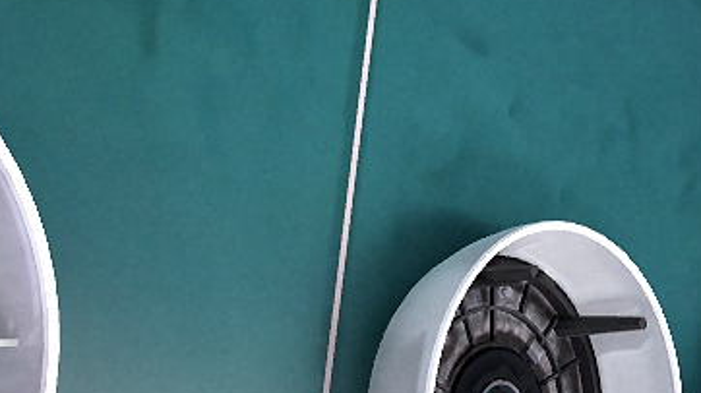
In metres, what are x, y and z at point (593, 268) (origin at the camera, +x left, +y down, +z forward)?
(-0.079, 0.023, 0.424)

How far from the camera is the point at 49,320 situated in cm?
23.4

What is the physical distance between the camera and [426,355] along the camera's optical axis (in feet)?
1.173

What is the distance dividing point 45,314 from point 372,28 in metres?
0.193

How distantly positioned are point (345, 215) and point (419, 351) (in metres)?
0.051

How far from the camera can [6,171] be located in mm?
231

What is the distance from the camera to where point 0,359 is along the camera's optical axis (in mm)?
242

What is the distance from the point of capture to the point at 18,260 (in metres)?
0.238

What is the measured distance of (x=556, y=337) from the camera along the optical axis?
0.437 metres

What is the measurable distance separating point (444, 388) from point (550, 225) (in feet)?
0.192

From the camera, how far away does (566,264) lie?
42.6 cm

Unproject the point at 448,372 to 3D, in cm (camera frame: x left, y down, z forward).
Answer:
(-3.0, 5.4, 40.2)

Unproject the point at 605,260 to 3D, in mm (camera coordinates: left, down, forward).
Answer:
(-81, 20, 419)

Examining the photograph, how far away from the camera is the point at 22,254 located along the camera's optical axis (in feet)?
0.777

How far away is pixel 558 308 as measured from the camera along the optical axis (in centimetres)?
43.6
